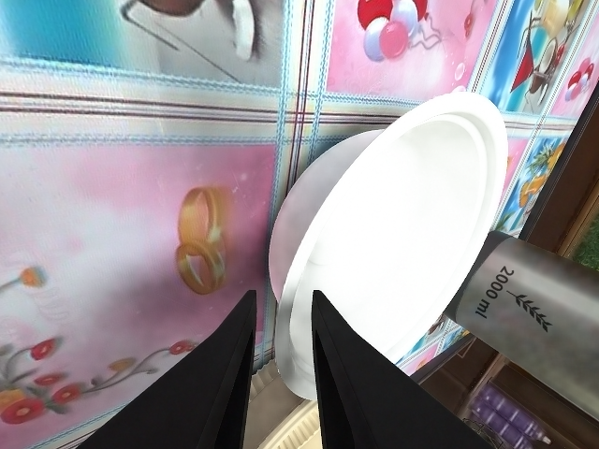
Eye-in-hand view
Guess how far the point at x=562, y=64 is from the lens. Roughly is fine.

27 centimeters

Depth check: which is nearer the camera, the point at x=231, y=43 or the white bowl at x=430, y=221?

the point at x=231, y=43

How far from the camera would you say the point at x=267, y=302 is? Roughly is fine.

17 centimeters

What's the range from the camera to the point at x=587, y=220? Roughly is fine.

87 centimeters

